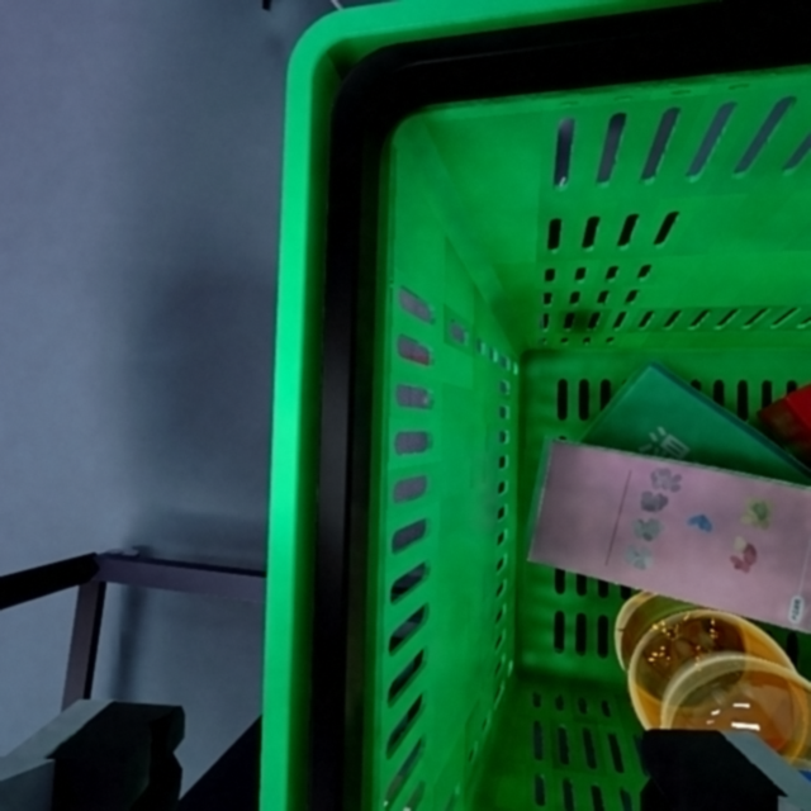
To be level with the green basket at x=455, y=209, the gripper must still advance 8.2 cm.
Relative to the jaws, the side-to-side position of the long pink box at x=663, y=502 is 9.5 cm to the right.
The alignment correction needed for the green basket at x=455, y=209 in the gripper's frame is 1.4 cm to the right and 12.0 cm up.
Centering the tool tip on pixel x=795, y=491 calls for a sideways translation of 13.8 cm to the right.
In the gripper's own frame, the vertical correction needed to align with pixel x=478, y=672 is 4.7 cm down.
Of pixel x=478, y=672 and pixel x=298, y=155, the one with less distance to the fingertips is pixel x=298, y=155.
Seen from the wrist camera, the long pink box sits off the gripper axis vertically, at 2.4 cm up.
